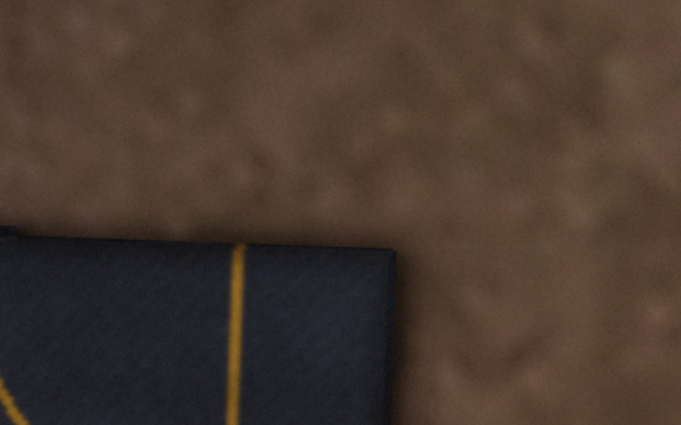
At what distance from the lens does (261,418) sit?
0.748ft

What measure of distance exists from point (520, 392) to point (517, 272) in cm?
2.3

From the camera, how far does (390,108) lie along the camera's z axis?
23.5 cm

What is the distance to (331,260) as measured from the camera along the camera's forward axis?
0.23 meters

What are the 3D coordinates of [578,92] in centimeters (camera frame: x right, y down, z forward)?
(4.6, -2.3, 22.8)

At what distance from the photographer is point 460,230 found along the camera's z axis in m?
0.23

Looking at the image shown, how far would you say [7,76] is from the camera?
0.25 m

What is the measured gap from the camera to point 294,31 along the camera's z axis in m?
0.24

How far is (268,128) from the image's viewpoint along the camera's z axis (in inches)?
9.44

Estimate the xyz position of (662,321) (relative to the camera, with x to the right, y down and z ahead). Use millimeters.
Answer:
(61, 21, 224)

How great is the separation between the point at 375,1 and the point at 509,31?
0.088 feet

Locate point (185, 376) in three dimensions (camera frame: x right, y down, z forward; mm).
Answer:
(-29, 31, 231)

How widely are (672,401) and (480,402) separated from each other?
0.119 ft

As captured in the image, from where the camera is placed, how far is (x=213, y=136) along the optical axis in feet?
0.79

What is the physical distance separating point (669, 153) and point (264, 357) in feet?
0.28

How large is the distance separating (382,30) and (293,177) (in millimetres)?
34

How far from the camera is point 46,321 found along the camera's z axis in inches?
9.33

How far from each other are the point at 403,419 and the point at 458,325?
0.02 metres
